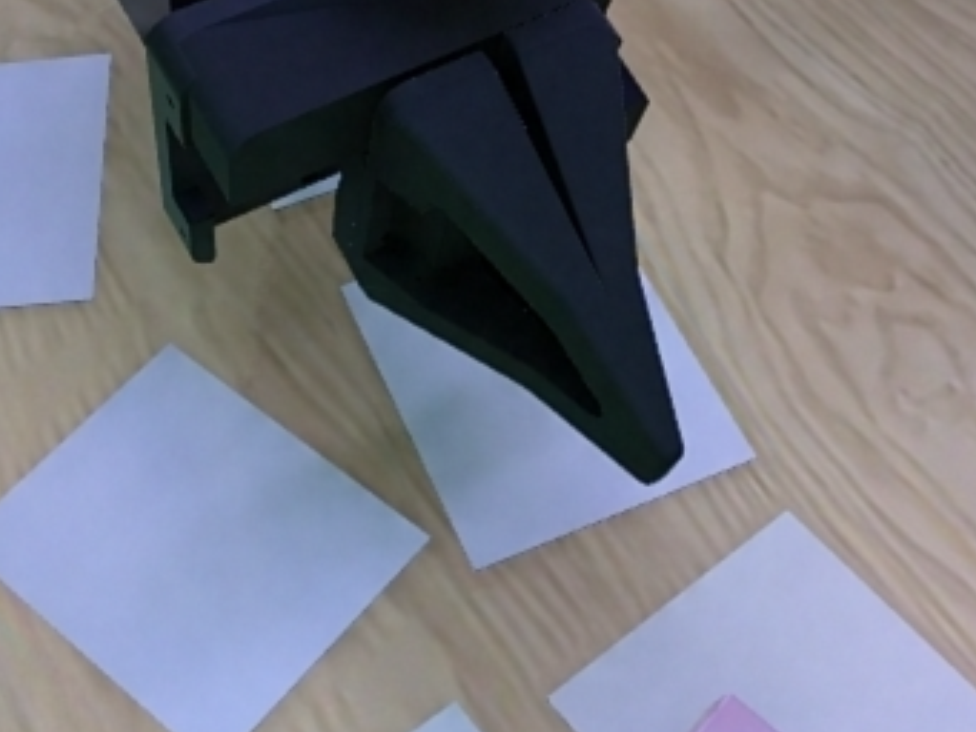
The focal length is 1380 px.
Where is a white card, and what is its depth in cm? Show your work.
Location: (216, 490)
Edge pixels: (88, 657), (290, 432)
Size in the image = sqrt((290 - 88)**2 + (657 - 432)**2) = 302 px
Actual size ~ 8.9 cm
Depth = focal length * actual size / size in the image = 1380 * 8.9 / 302 = 40.7 cm
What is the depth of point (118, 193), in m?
0.471
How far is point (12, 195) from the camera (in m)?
0.472
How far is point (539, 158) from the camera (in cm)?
23.4
